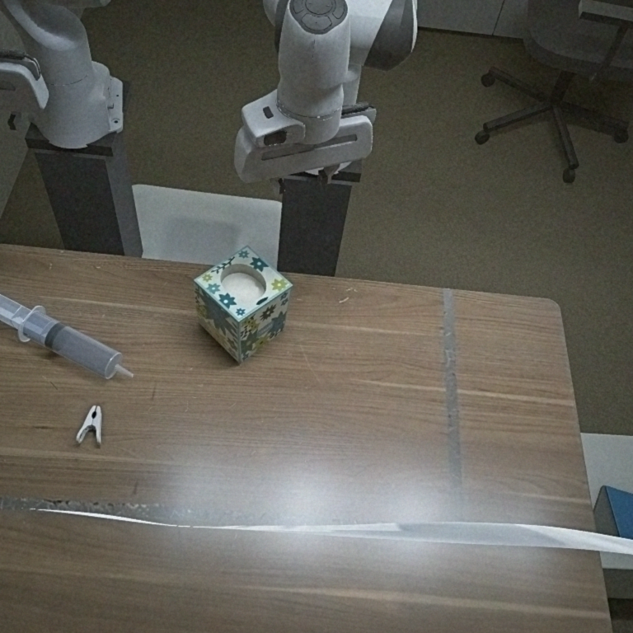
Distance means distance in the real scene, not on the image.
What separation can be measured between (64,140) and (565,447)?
108.7cm

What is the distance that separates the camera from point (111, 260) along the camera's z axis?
4.229 ft

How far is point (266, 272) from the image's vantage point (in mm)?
1144

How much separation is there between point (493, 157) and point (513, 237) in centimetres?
40.9

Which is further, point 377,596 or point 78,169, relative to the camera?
point 78,169

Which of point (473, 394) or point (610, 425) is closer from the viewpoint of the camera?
point (473, 394)

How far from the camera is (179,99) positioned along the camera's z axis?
9.187 ft

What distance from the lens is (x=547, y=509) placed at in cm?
110.4

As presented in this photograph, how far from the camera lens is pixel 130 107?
2.748 meters

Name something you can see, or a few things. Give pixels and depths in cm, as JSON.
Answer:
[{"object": "white clothespin", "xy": [96, 426], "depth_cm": 109.3}, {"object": "floral tissue box", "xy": [246, 314], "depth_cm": 109.4}, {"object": "clear syringe", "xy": [97, 363], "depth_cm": 112.4}]

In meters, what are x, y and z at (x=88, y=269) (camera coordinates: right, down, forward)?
(-0.408, -0.085, 1.273)

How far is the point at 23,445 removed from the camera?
1082 mm

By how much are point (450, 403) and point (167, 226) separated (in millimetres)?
1073

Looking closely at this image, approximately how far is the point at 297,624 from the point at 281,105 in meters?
0.700

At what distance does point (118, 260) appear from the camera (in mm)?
1289

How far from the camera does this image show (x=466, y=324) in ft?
4.212

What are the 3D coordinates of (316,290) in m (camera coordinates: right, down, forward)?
(0.001, -0.047, 1.294)

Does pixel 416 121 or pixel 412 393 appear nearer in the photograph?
pixel 412 393
